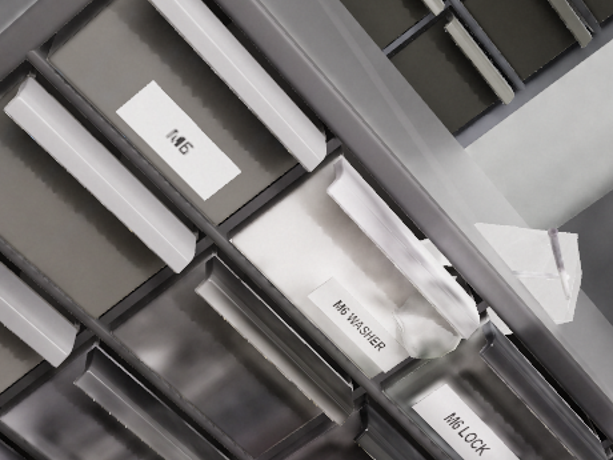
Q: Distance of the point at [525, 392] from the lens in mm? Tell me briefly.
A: It's about 310 mm away.
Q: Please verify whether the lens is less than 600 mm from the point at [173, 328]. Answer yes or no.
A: yes
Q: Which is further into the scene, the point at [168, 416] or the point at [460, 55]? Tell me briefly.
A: The point at [460, 55] lies farther out.
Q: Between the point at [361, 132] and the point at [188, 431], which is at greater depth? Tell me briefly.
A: Looks like the point at [188, 431].
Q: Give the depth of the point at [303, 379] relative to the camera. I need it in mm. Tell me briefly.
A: Around 301 mm.
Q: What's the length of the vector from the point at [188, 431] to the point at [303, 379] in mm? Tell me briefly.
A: My estimate is 43 mm.
